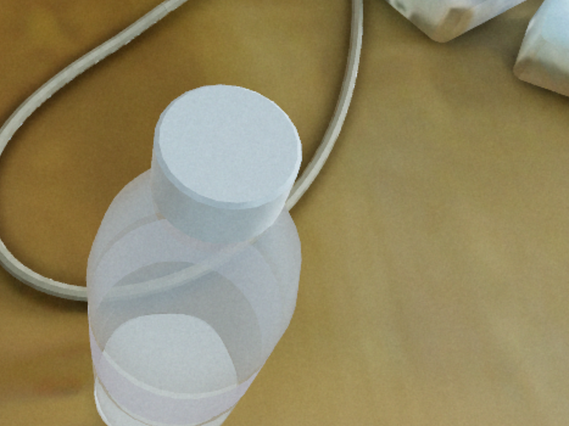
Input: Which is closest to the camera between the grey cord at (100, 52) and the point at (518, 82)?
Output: Should be the grey cord at (100, 52).
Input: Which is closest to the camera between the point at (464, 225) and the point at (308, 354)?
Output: Should be the point at (308, 354).
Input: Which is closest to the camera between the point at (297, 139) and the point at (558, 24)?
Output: Should be the point at (297, 139).
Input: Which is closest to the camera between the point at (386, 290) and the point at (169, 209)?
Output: Should be the point at (169, 209).
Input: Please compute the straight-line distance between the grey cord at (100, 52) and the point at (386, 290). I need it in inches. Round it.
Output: approx 9 in
